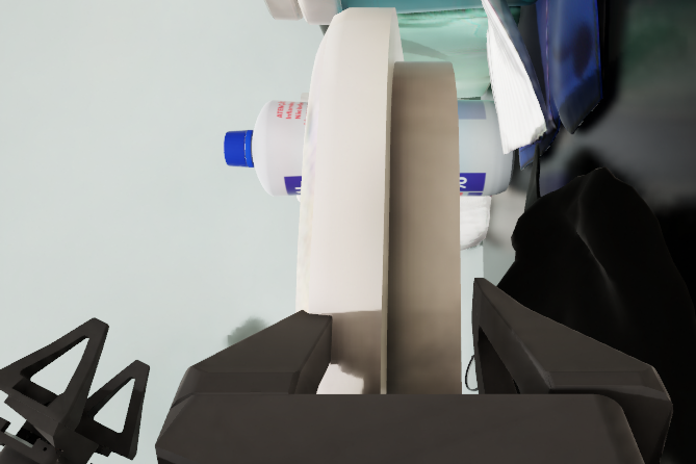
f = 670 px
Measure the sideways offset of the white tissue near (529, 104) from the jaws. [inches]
3.1 in to the right.

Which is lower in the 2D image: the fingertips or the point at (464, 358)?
The point at (464, 358).

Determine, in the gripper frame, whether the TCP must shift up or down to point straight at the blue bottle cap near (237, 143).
Down.

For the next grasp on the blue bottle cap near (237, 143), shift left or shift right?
Left.

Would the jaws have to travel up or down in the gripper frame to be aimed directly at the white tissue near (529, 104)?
Down.

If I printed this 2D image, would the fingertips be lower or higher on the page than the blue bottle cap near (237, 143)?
Lower.

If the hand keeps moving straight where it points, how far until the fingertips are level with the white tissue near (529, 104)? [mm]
Around 262 mm.

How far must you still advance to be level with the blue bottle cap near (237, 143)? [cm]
Around 38.3 cm.

